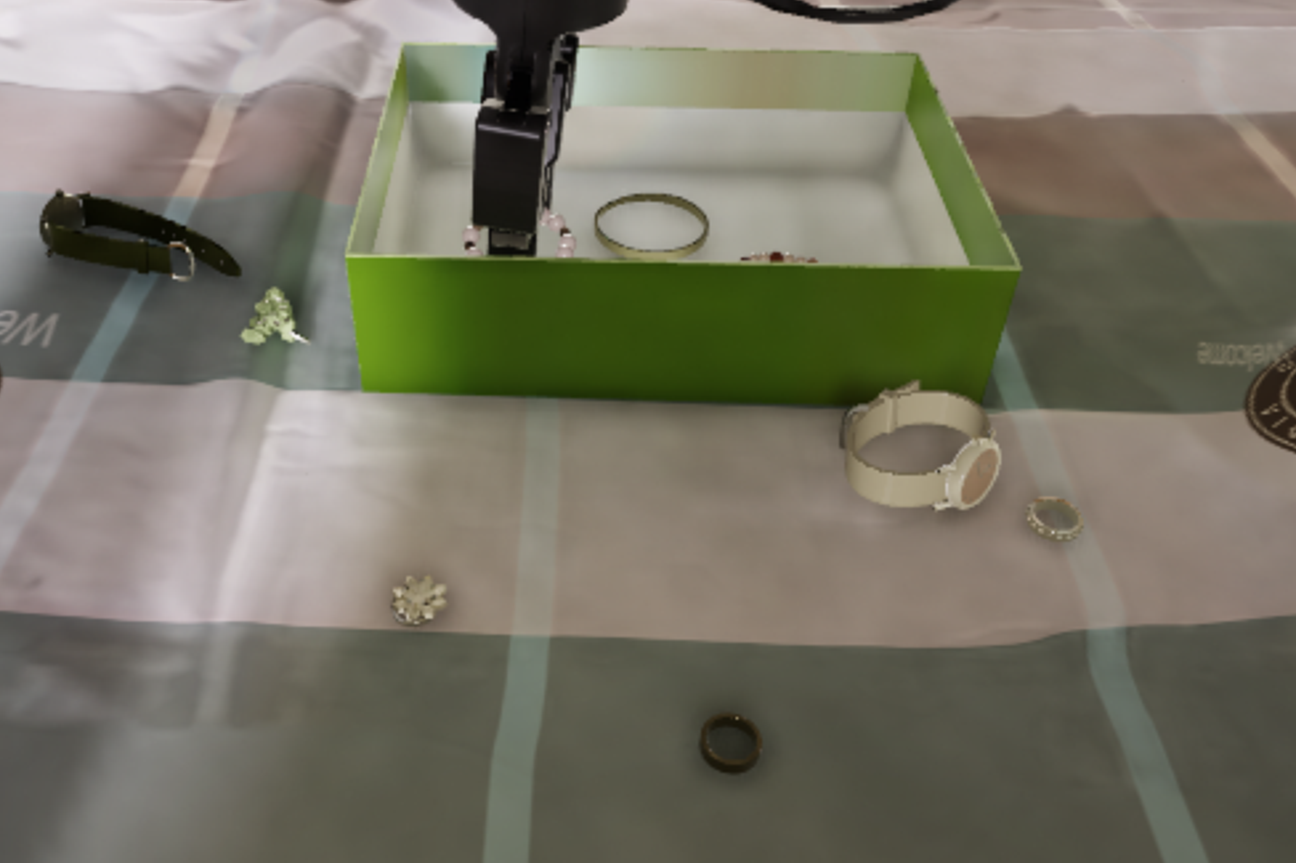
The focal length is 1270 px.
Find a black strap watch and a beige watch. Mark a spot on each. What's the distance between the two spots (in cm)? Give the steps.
Black strap watch: pixel (67, 208), depth ~ 64.0 cm
Beige watch: pixel (957, 479), depth ~ 49.7 cm
Gap in the image plane ~ 41.8 cm
Depth gap = 64.0 - 49.7 = 14.3 cm
Total distance = sqrt(gap in the image plane**2 + depth gap**2) = sqrt(41.8**2 + 14.3**2) = 44.2 cm
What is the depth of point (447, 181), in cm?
70.3
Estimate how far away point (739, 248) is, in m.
0.655
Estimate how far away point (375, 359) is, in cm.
55.4
